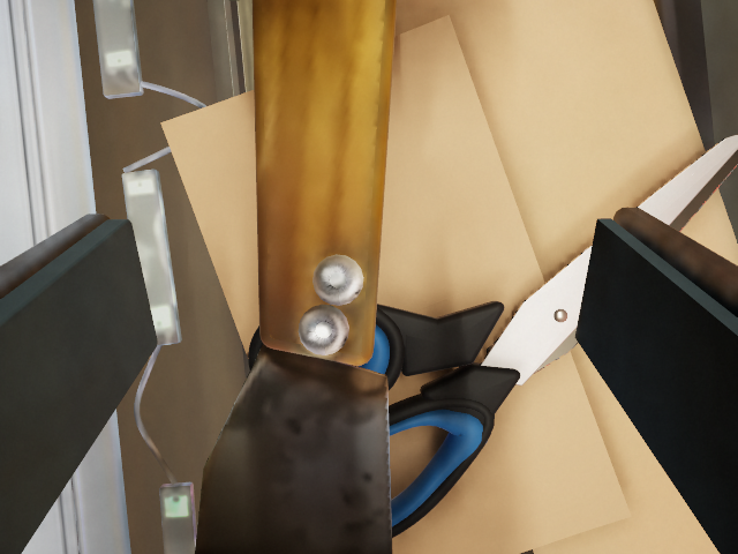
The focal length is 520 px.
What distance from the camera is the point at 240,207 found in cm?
18.4

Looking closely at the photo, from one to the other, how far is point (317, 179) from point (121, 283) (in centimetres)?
6.3

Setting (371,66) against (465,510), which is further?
(465,510)

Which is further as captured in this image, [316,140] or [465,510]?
[465,510]

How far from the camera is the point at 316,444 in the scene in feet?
0.45

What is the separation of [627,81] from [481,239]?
0.08 meters

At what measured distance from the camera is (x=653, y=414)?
61 millimetres

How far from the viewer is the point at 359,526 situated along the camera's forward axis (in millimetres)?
136

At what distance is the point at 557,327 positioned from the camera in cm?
17.7

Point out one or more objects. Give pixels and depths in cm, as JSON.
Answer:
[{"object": "paint scraper", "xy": [323, 126], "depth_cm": 12.6}]

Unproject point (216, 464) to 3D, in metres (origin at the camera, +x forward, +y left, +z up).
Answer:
(0.136, 0.040, -0.049)

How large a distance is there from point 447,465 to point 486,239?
0.255ft

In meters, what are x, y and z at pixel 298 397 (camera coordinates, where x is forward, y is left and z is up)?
(0.136, 0.018, -0.031)

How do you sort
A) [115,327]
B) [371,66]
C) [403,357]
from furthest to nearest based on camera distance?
[403,357] > [371,66] > [115,327]

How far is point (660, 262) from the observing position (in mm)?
61

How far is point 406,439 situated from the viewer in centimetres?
18.5

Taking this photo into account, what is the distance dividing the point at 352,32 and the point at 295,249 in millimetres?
54

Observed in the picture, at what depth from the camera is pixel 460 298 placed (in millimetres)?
184
